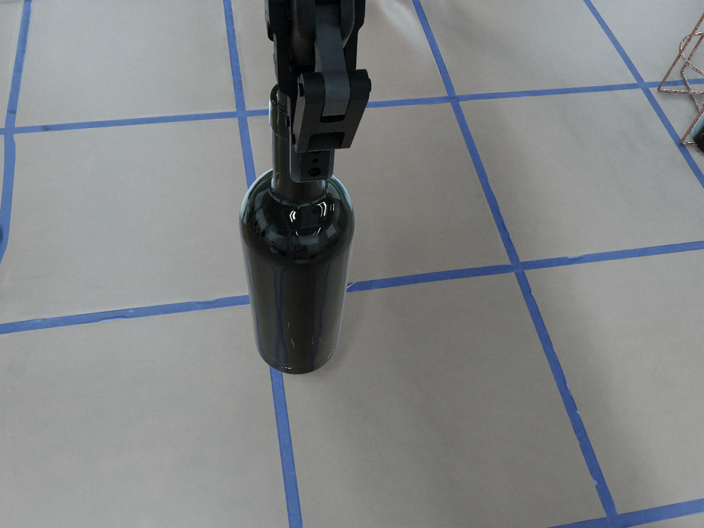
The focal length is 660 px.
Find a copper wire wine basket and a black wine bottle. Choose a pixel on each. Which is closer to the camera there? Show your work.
Copper wire wine basket: at (692, 67), depth ≈ 73.8 cm
Black wine bottle: at (276, 246), depth ≈ 37.3 cm
Compare the depths: 37.3 < 73.8
Closer to the camera: black wine bottle
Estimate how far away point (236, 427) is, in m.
0.525
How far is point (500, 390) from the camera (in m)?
0.560
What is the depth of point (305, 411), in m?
0.536
